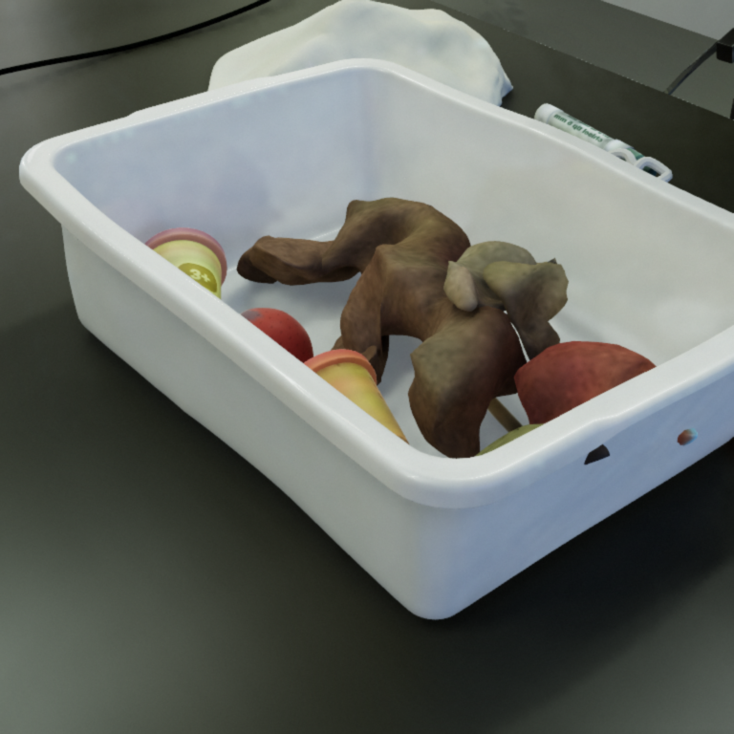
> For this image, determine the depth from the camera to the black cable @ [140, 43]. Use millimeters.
~1049 millimeters
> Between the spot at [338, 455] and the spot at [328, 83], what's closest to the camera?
the spot at [338, 455]
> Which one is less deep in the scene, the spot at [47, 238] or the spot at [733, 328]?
the spot at [733, 328]
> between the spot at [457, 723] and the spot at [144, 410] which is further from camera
the spot at [144, 410]
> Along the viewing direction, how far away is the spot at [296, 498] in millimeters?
~547 millimeters
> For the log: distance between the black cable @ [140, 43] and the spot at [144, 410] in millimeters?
~538 millimeters
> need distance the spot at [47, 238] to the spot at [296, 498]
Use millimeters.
~319 millimeters
